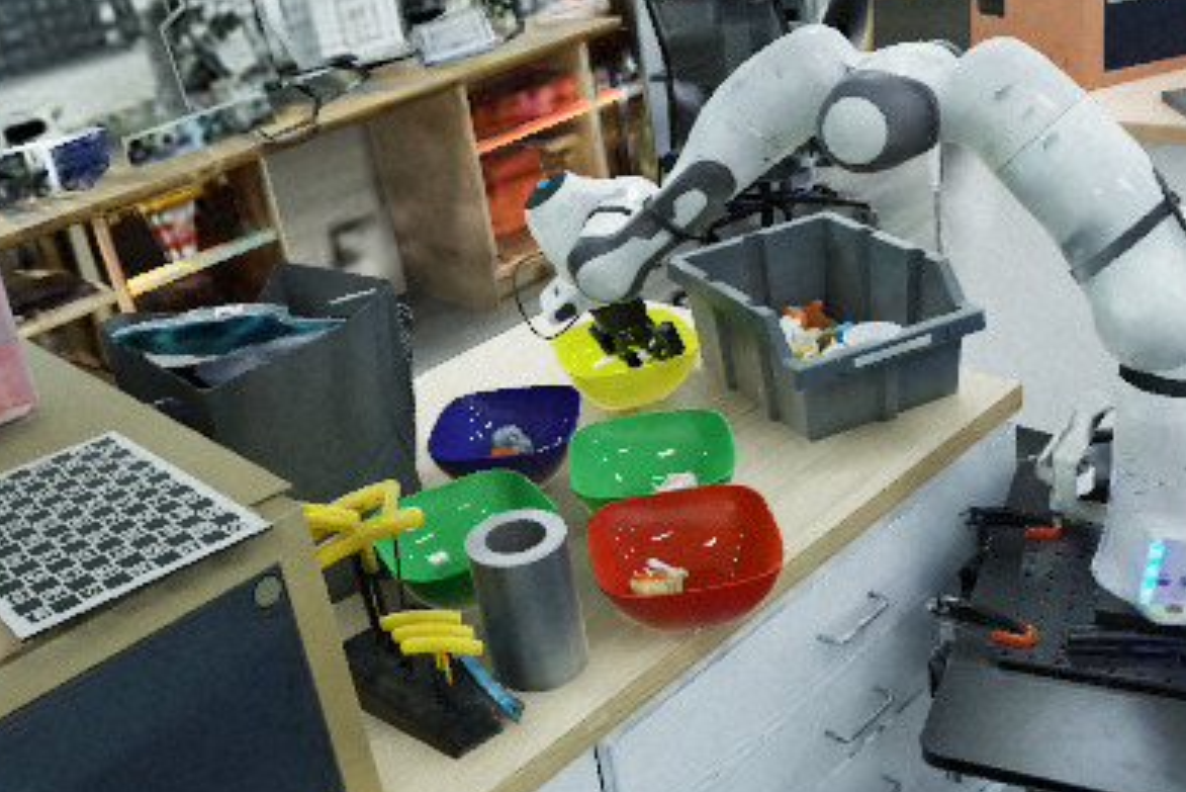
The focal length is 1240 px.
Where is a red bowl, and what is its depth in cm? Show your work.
Pixel: (723, 526)
Endpoints: (595, 577), (782, 539)
Size in the image = sqrt((782 - 595)^2 + (577 - 539)^2) = 191 px
Actual size: about 19.9 cm
Distance from the camera = focal length * actual size / size in the image = 1240 * 19.9 / 191 = 129.2 cm
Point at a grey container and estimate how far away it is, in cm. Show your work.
Pixel: (741, 274)
Endpoints: (700, 362), (959, 285)
Size in the image = sqrt((959 - 700)^2 + (362 - 285)^2) = 270 px
Actual size: about 38.1 cm
Distance from the camera = focal length * actual size / size in the image = 1240 * 38.1 / 270 = 175.0 cm
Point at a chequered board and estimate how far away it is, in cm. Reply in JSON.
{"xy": [110, 499], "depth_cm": 104.1}
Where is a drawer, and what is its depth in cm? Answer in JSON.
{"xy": [671, 760], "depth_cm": 130.0}
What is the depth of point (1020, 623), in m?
1.335
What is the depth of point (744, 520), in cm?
137.0
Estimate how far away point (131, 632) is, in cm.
92.9
